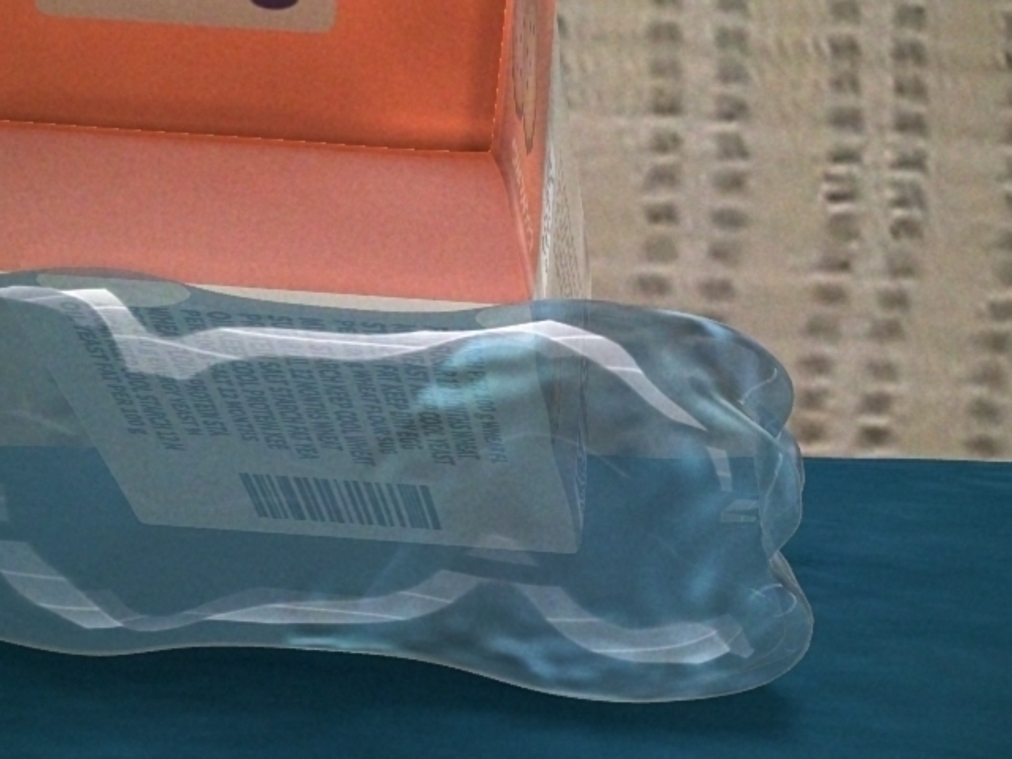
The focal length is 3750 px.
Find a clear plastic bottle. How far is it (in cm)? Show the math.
Position in the image: (595, 464)
Edges: (393, 655), (416, 311)
Size in pixels = √((416 - 393)² + (655 - 311)²) = 345 px
Physical size ≈ 5.3 cm
Depth = focal length × physical size / size in pixels = 3750 × 5.3 / 345 = 57.6 cm
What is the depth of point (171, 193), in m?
0.55
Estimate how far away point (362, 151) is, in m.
0.53
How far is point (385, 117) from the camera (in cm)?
52.6
